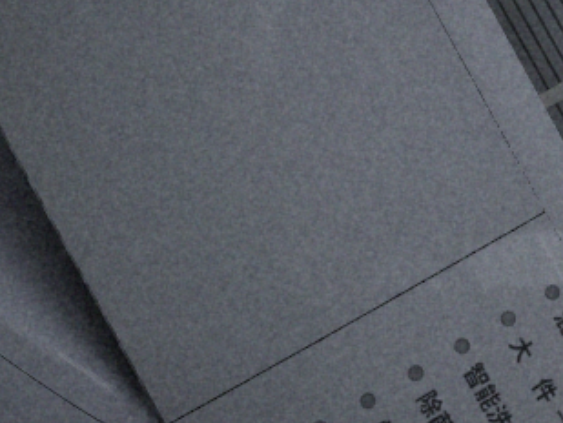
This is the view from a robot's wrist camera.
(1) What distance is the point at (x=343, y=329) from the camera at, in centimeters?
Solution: Looks like 15.3 cm.
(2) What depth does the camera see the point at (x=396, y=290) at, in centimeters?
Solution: Close to 15.3 cm.
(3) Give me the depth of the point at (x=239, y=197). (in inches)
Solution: The point at (x=239, y=197) sits about 6.1 in away.
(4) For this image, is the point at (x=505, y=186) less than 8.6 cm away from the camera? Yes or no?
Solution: No.
